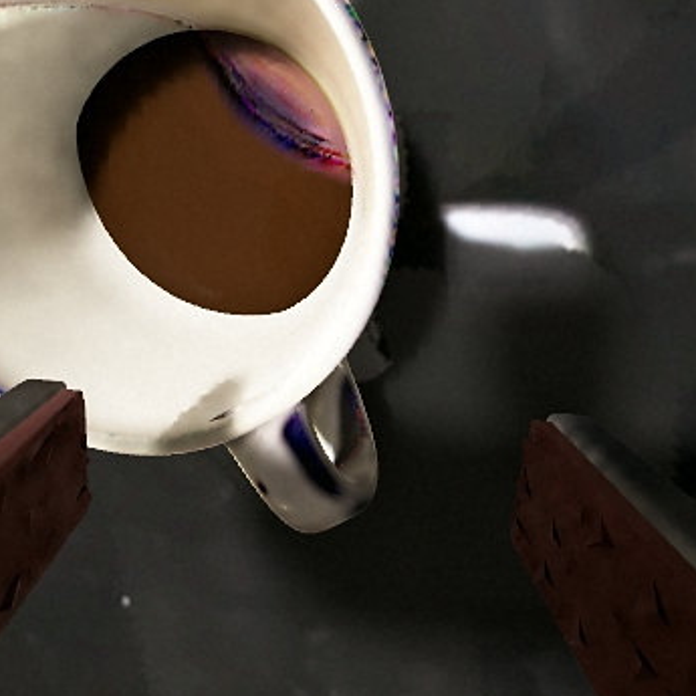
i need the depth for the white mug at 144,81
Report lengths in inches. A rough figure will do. 5 inches
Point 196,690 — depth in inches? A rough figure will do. 8 inches
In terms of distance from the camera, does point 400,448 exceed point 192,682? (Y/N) N
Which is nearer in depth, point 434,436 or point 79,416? point 79,416
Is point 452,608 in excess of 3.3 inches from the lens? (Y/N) Y
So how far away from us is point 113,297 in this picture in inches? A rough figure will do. 5 inches
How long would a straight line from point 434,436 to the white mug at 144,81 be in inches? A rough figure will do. 5 inches
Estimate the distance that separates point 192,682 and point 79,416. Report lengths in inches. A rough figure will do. 7 inches
